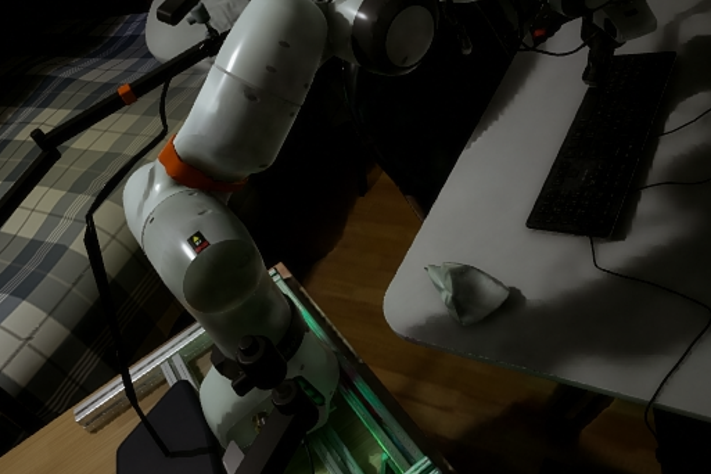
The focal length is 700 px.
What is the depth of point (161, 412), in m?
1.043
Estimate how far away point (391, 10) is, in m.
0.732
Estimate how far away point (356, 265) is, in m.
2.239
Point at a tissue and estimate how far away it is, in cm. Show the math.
Location: (464, 304)
Edge pixels: (456, 263), (487, 315)
Span in the image = √((487 − 456)² + (315 − 263)²) = 61 px
True span ≈ 9.0 cm
Distance = focal length × true span ÷ span in the image = 700 × 9.0 ÷ 61 = 103.3 cm
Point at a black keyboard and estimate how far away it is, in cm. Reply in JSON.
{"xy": [571, 207], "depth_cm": 112.2}
